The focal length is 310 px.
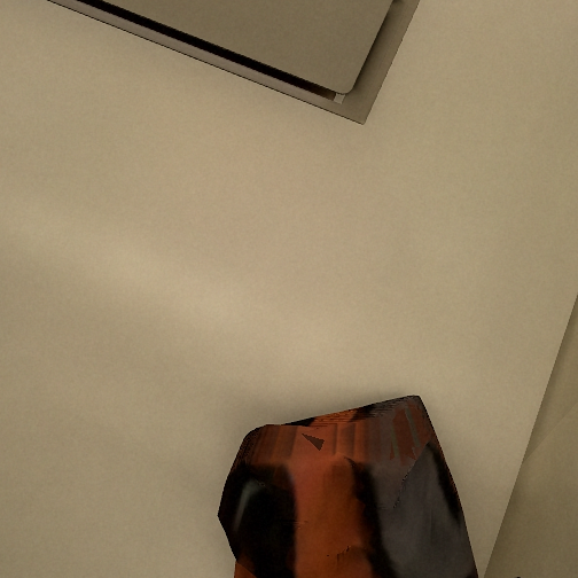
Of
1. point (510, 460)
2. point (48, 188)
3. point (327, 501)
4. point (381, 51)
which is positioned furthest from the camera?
point (381, 51)

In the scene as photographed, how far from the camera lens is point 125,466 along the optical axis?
7.96 inches

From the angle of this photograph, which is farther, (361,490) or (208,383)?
(208,383)

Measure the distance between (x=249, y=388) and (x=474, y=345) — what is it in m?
0.164

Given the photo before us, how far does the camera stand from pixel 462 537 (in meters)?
0.137

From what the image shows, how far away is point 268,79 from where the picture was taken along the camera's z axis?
270mm

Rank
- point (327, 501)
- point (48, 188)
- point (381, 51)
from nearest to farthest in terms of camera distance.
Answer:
point (327, 501) → point (48, 188) → point (381, 51)

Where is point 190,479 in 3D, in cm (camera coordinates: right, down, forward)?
(-6.7, 13.1, 20.0)

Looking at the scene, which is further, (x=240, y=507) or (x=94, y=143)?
(x=94, y=143)

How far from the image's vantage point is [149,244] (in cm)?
23.9

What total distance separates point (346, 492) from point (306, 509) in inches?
0.91

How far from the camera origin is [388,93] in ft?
0.882

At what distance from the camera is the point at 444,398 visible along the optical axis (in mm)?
212

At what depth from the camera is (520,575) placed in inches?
6.99

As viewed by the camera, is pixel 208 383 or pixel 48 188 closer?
pixel 208 383

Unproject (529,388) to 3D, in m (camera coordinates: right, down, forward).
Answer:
(0.170, 0.072, 0.214)

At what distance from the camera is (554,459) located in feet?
0.640

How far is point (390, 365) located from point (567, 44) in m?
0.304

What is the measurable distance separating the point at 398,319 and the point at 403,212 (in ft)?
0.270

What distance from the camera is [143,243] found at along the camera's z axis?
0.240 meters

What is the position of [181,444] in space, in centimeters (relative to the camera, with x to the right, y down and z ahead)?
(-7.4, 10.9, 20.5)

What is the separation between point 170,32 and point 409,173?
0.750 ft

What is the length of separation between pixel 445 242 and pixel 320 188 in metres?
0.103
